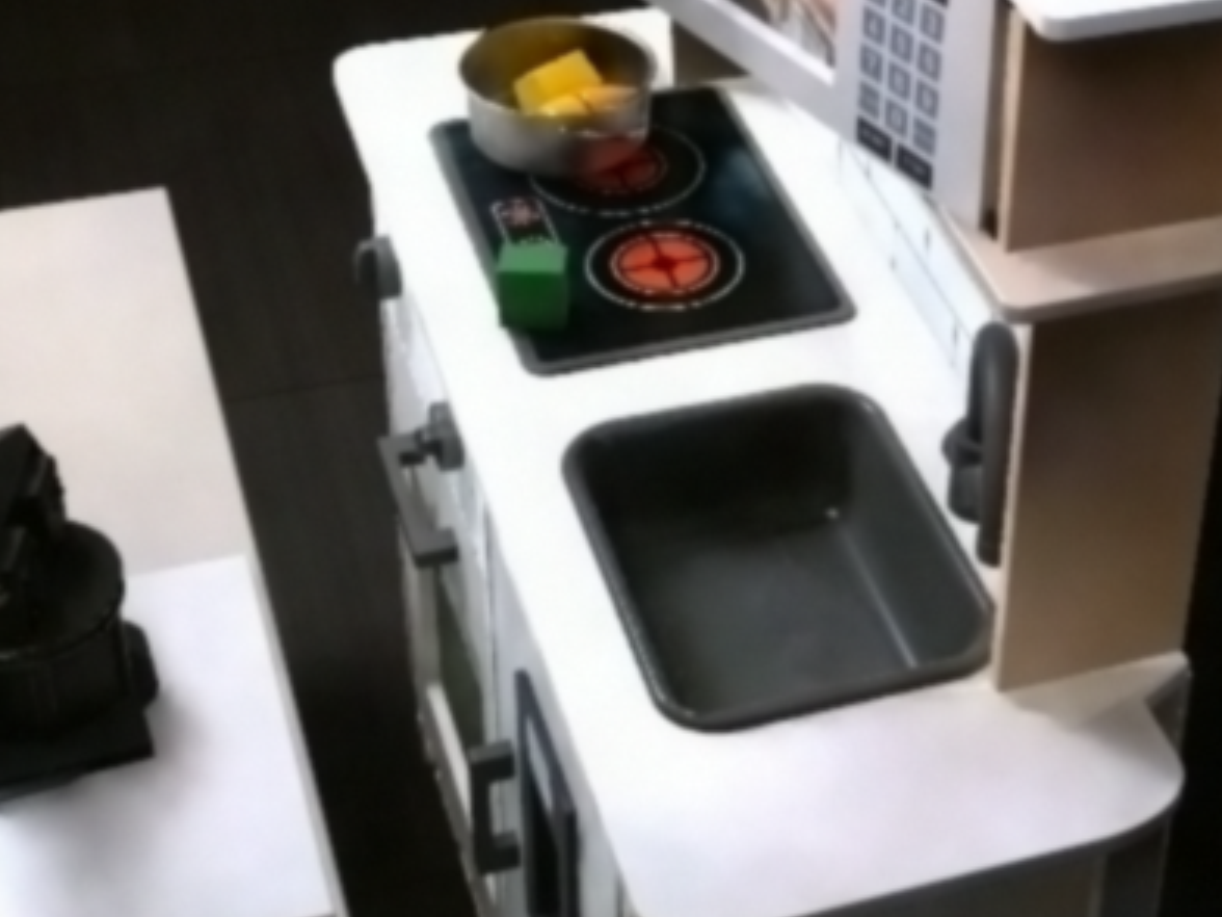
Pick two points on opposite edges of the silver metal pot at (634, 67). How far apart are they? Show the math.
Real size ≈ 11.1 cm
Edge pixels: (468, 98), (650, 98)
Size in the image = 650 - 468 = 182 px
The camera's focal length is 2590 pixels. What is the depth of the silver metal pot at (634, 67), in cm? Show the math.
Distance from the camera = focal length * real size / size in the image = 2590 * 11.1 / 182 = 158.0 cm
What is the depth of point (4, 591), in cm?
126.4
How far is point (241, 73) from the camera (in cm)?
275.7
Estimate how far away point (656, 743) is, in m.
1.205
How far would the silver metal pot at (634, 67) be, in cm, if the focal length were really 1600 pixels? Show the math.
Distance from the camera = focal length * real size / size in the image = 1600 * 11.1 / 182 = 97.6 cm
